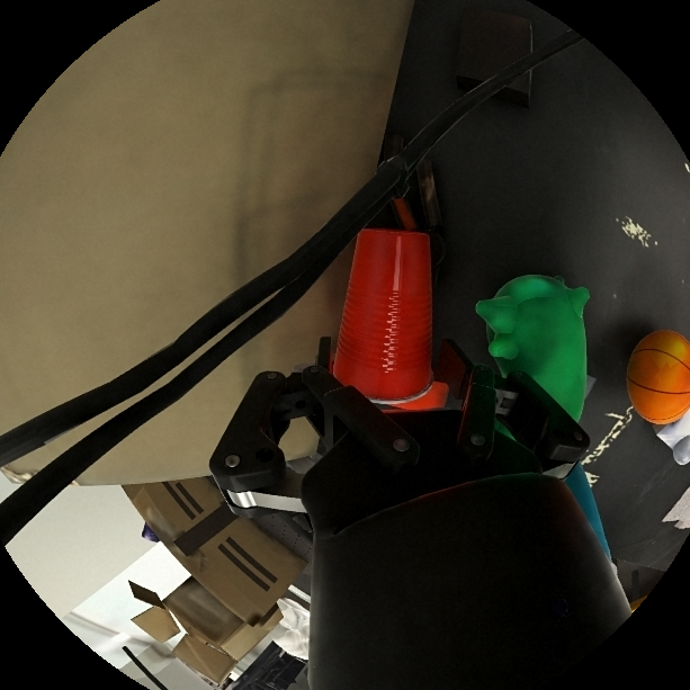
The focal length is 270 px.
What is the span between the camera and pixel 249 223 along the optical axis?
0.428 feet

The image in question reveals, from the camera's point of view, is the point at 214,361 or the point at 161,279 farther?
the point at 161,279

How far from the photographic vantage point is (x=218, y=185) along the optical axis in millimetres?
111

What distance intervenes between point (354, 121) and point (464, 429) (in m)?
0.164

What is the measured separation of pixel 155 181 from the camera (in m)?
0.094

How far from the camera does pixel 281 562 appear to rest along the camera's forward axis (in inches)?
14.14

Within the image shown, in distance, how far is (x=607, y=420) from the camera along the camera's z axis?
14.5cm

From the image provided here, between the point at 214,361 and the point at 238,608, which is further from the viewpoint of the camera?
the point at 238,608

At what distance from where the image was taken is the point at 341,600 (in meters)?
0.033

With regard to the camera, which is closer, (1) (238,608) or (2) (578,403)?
(2) (578,403)

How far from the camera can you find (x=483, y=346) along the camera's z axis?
189mm

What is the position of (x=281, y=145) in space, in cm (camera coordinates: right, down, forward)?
(-3.3, -10.5, 11.3)

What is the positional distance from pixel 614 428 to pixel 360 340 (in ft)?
0.768

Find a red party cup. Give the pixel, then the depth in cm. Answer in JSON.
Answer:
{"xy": [402, 287], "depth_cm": 14.3}

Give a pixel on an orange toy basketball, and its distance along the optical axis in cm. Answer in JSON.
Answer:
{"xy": [647, 378], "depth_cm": 8.8}

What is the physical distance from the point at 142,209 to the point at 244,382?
134mm

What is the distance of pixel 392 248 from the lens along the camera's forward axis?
137mm

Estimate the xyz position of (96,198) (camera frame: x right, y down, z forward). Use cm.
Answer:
(-12.5, -7.4, 8.0)
